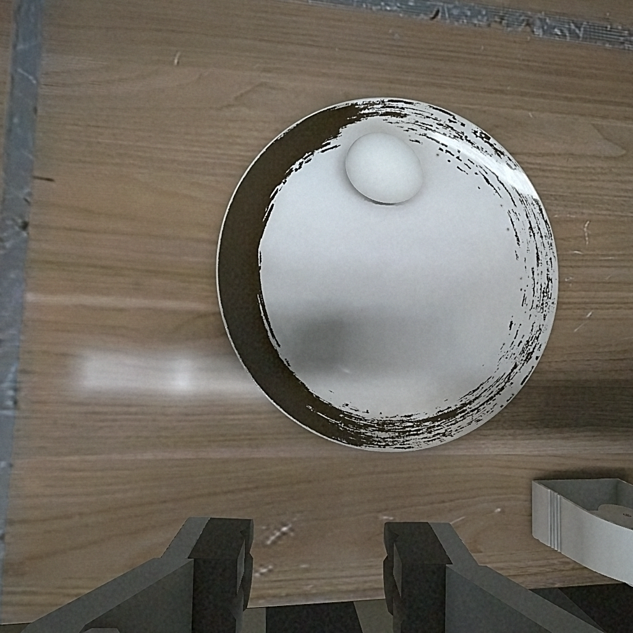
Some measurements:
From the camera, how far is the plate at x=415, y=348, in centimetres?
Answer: 27.4 centimetres.
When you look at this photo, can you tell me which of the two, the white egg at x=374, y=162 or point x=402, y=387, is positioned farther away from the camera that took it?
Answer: Point x=402, y=387.
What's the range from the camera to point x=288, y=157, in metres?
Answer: 0.256 metres.
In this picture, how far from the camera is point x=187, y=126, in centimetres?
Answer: 25.9 centimetres.
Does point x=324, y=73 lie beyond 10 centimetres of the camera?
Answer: Yes.
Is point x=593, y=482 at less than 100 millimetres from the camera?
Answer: No.
